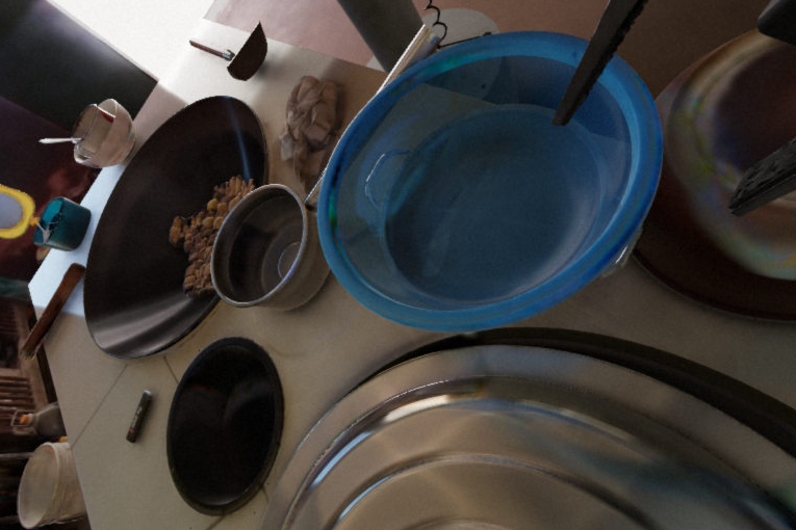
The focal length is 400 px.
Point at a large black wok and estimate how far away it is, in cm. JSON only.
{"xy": [121, 262], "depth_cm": 96.4}
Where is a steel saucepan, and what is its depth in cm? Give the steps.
Pixel: (273, 266)
Edge pixels: (266, 185), (271, 309)
Apparent size = sqrt((271 - 266)^2 + (309 - 185)^2) = 124 px
Actual size ≈ 17.3 cm
Distance = focal length * actual size / apparent size = 400 * 17.3 / 124 = 55.8 cm
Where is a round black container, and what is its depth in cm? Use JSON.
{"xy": [225, 435], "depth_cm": 69.2}
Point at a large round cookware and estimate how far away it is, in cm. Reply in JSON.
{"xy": [580, 336], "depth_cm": 36.5}
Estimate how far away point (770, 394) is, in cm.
29.7
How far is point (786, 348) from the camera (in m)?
0.30
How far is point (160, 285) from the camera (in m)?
0.95
